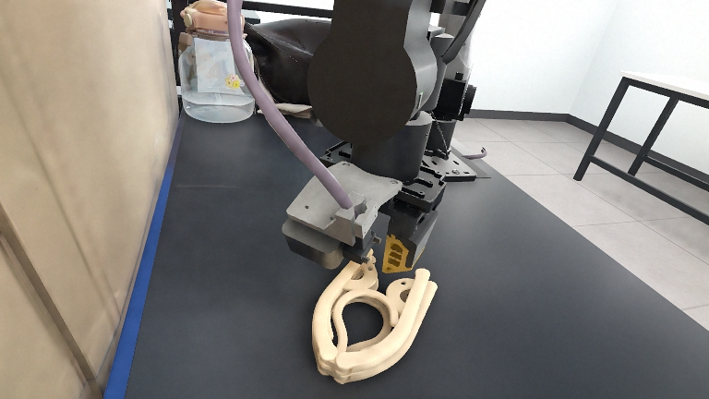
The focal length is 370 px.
[request] Depth to the beige folding hanger at <350, 364>, please. [mm] Leave out the unit.
[reply] 243
[request] How far off is pixel <260, 330> from whoever took this picture? [mm] Leave out the unit.
[reply] 279
[request] Work out how much farther pixel <323, 151> lies from the camera than pixel <393, 146> does. [mm] Leave out the unit.
[reply] 325
[request] Which of pixel <347, 358> and pixel <280, 56> is the camera farther from?
[reply] pixel <280, 56>
[request] Pixel <347, 358> to the beige folding hanger at <350, 364>, how far? [mm] Leave out the unit.
[reply] 4
[request] Calculate the distance from pixel <533, 380> to pixel <393, 146>. [mm] Leave out the unit.
[reply] 203
[request] At what distance from the camera does pixel <98, 113> appear? [mm] Leave out the unit.
[reply] 254
